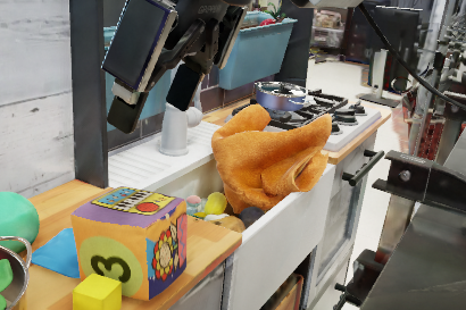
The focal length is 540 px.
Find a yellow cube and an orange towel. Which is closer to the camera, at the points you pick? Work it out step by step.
Yellow cube: pixel (86, 299), depth: about 44.3 cm
Orange towel: pixel (260, 155), depth: about 80.5 cm
Depths: 44.3 < 80.5
Closer: yellow cube
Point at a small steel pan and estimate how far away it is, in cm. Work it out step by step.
Location: (268, 103)
Opposite edges: (255, 97), (307, 104)
Span in the image = sqrt((307 - 255)^2 + (104 - 97)^2) = 52 px
True span: about 10.1 cm
Depth = focal length * true span / span in the image = 540 * 10.1 / 52 = 104.9 cm
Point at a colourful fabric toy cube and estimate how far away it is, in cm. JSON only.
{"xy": [156, 234], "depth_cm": 46.5}
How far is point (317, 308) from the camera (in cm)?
115.5
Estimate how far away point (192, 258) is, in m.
0.562
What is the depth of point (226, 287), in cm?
63.8
